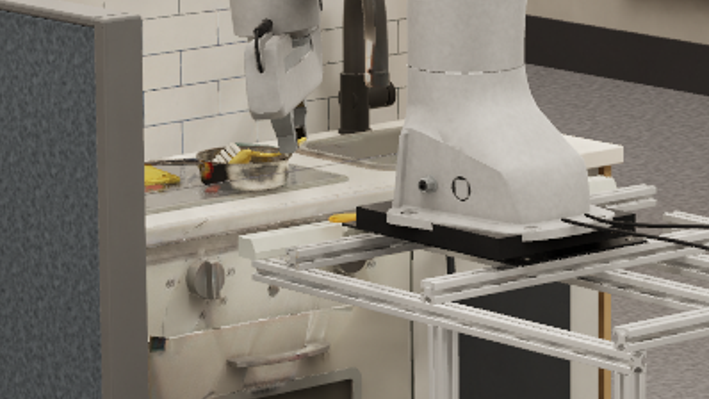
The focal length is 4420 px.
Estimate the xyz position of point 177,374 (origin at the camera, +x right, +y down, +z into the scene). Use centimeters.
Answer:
(-17.3, 17.2, 432.4)

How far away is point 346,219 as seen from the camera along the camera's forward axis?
426.4 centimetres

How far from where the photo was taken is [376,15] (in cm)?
460.2

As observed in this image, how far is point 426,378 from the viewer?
4.541 m

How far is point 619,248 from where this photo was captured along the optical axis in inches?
162.75

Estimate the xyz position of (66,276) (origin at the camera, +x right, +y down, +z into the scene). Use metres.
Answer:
(-0.268, 0.072, 4.120)

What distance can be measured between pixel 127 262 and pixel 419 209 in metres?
0.280

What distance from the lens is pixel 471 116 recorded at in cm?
409.6

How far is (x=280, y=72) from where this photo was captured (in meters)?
4.324

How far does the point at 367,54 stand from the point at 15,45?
57.7 centimetres

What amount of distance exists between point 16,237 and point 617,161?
0.771 m

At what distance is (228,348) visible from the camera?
14.310ft

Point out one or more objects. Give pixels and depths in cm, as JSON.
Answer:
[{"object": "oven knob", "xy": [211, 269], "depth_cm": 430.8}]

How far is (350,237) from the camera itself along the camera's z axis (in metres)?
4.193

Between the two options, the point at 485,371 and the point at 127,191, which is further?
the point at 485,371

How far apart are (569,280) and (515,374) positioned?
1.522 ft

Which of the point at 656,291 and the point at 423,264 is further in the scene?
the point at 423,264

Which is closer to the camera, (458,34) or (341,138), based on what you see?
(458,34)
